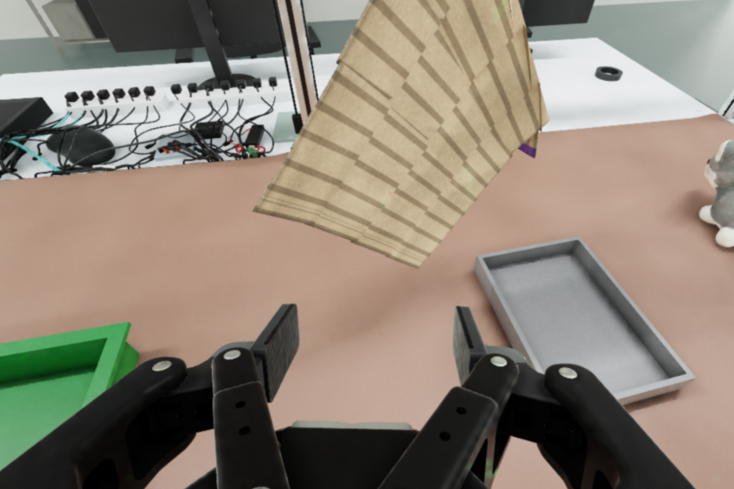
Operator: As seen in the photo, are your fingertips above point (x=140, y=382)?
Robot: yes
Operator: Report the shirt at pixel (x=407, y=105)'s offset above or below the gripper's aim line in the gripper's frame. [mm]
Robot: 110 up
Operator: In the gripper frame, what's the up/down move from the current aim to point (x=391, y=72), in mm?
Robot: 135 up
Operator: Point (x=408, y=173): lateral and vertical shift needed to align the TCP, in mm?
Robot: 16 to the right; 42 up
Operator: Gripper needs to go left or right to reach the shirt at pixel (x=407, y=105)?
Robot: right
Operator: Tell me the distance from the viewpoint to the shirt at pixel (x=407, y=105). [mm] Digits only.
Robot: 352
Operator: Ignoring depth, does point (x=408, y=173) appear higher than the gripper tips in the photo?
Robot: yes
